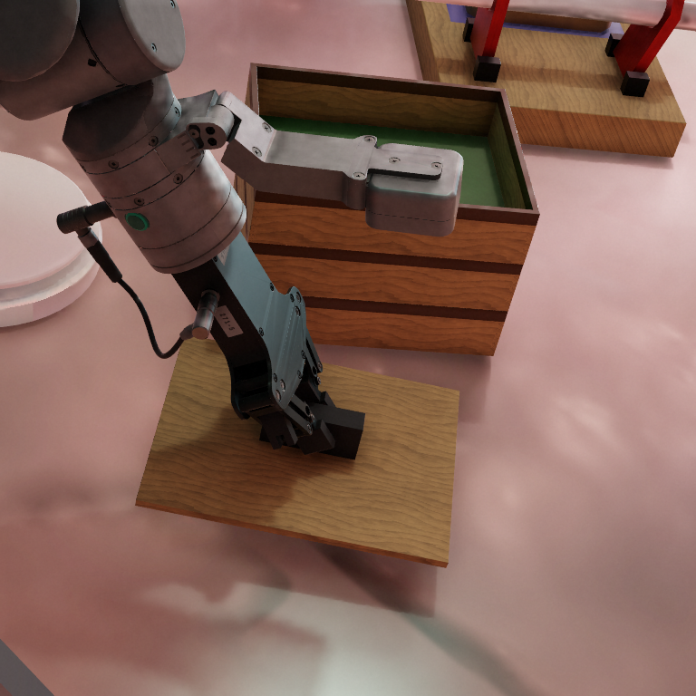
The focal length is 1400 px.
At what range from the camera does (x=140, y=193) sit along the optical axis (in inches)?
26.18

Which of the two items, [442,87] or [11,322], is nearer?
[11,322]

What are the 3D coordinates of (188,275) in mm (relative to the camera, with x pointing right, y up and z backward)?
(-80, 36, -704)

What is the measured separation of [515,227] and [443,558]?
0.21 m

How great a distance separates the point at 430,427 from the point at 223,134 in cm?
25.5

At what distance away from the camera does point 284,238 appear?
0.84m

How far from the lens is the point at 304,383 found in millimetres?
785

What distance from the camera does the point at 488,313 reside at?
0.90 meters

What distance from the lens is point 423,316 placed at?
895 millimetres

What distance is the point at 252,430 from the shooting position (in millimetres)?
804

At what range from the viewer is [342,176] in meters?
0.66

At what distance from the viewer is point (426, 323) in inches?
35.40

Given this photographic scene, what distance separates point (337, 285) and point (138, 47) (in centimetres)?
28.8

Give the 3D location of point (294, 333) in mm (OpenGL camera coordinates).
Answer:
(-29, 8, -769)

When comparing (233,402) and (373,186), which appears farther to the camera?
(233,402)

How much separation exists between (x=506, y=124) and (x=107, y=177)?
34.2cm

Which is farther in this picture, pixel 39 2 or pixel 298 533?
pixel 298 533

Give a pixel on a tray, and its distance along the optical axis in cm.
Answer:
(363,321), 89.3 cm
